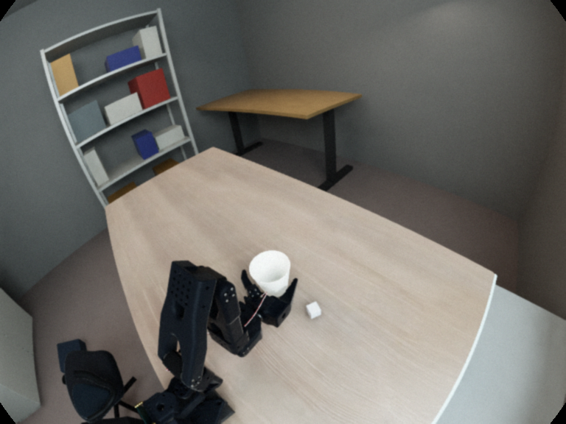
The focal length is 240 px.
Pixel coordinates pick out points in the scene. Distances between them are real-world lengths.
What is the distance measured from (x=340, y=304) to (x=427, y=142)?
1816mm

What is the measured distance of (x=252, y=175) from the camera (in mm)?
806

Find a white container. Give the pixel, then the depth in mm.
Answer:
(277, 271), 451 mm

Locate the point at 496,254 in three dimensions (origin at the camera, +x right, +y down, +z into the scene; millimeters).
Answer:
(1466, 291, 1127)

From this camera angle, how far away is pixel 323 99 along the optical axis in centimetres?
162.5

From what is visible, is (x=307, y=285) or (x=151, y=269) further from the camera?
(x=151, y=269)

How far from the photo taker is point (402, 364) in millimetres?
284

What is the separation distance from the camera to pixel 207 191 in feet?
2.528

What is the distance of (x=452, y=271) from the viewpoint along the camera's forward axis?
1.284 ft

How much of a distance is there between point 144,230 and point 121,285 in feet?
3.842

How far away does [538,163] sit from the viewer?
0.958 meters

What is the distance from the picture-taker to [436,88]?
1.332m

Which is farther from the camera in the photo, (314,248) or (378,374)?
(314,248)

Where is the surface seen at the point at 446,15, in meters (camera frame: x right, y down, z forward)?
(1.124, -1.358, 0.923)

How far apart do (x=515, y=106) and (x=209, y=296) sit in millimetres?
1995

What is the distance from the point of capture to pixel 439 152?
5.253 ft

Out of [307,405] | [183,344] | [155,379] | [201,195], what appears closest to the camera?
[183,344]

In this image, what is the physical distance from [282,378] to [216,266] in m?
0.286
